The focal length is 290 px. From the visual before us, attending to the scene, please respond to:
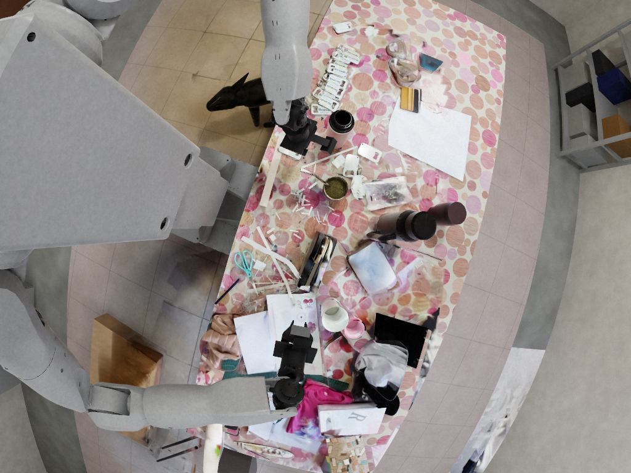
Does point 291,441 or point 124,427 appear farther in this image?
point 291,441

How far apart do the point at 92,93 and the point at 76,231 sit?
14.6 cm

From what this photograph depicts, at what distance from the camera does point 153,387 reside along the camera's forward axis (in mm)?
502

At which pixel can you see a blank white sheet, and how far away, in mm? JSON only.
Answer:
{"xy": [254, 348], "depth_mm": 956}

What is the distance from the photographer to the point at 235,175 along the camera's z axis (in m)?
1.495

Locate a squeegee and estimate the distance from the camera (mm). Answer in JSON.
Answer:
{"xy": [406, 103], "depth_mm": 993}

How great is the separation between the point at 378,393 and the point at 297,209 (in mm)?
756

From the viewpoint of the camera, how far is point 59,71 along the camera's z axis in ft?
0.451

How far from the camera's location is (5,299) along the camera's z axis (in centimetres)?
19.5

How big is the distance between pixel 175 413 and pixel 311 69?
0.794m

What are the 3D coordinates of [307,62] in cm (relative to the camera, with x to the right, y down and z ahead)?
(-1.8, -37.5, 54.4)

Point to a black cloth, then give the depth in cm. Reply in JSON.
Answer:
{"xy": [360, 385], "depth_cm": 98.9}

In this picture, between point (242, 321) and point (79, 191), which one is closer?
point (79, 191)

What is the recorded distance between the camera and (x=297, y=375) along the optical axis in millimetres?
571

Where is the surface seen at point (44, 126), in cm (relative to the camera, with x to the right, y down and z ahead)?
(-22.1, -9.0, 14.8)

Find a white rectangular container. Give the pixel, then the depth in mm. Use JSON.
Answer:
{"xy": [351, 419], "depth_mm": 947}

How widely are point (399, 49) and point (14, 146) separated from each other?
1.229m

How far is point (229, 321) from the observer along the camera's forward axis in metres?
0.949

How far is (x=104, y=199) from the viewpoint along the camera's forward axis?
0.894 feet

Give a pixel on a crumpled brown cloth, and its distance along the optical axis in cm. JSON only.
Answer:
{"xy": [214, 343], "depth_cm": 93.3}

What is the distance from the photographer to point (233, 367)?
92.0 centimetres

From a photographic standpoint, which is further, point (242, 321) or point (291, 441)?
point (291, 441)
